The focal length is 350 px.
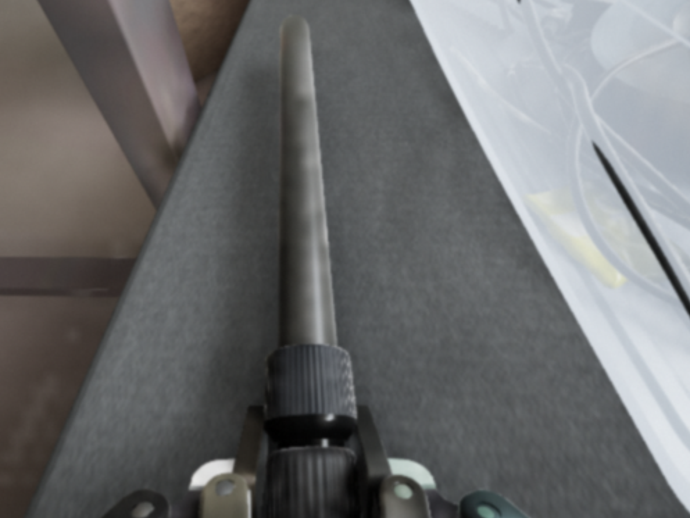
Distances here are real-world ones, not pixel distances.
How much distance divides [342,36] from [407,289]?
11.39 inches

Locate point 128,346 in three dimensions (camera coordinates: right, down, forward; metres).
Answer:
(-0.110, 0.044, 0.166)

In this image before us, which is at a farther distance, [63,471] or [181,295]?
[181,295]

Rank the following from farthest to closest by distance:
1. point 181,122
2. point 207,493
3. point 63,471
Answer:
point 181,122
point 63,471
point 207,493

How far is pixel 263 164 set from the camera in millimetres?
244

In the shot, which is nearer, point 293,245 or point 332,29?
point 293,245

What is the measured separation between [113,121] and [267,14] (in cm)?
21.5

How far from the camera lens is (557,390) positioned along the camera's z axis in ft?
0.57

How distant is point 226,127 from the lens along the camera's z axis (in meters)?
0.27

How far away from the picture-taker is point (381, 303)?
0.623ft

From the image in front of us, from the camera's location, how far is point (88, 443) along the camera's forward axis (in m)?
0.14

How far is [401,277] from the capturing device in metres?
0.20

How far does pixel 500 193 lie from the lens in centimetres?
23.9

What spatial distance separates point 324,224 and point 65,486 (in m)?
0.16

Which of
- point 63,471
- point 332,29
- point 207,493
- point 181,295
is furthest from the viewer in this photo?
point 332,29

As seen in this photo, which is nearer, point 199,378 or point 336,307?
point 199,378

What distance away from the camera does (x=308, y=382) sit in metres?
0.12

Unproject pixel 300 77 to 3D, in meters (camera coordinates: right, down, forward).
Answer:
(-0.030, -0.121, 0.227)

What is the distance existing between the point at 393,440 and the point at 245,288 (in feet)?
0.34

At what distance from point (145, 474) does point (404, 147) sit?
0.24m

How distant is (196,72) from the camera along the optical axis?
1064 millimetres

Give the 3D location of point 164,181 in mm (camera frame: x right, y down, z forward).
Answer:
(-188, -81, 341)

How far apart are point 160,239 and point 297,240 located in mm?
104
